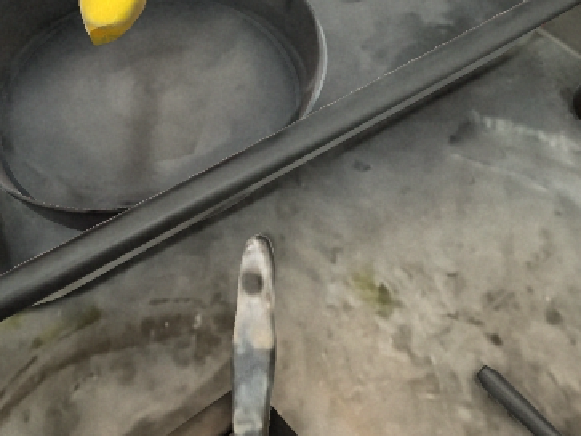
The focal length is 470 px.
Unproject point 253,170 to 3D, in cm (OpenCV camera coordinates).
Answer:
(-1.8, -2.2, 21.6)

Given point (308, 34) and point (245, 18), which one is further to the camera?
point (245, 18)

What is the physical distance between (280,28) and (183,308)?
260 mm

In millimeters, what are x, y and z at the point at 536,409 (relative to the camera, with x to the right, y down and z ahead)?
(138, 107, 303)

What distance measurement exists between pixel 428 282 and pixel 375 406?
3.51 inches

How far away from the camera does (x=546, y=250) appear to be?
35.9cm

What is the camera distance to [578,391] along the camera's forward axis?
1.044 feet

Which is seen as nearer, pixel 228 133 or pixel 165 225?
pixel 165 225

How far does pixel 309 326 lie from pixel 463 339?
0.318ft

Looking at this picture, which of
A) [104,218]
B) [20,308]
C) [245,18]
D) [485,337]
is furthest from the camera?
[245,18]

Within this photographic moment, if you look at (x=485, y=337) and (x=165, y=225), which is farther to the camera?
(x=485, y=337)

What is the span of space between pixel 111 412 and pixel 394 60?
359 mm

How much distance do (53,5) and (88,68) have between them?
7.5 cm

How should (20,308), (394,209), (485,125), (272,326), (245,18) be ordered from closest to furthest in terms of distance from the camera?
(20,308) < (272,326) < (394,209) < (485,125) < (245,18)

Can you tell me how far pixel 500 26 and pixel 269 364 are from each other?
0.713ft

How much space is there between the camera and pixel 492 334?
32.9cm

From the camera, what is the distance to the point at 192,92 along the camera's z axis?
0.390 m

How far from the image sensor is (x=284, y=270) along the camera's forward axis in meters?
0.334

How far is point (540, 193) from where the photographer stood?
1.250 ft

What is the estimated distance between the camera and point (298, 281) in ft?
1.088

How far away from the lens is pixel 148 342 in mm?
303

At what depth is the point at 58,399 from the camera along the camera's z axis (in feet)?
0.927

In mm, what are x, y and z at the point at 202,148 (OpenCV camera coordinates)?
(-71, -56, 365)
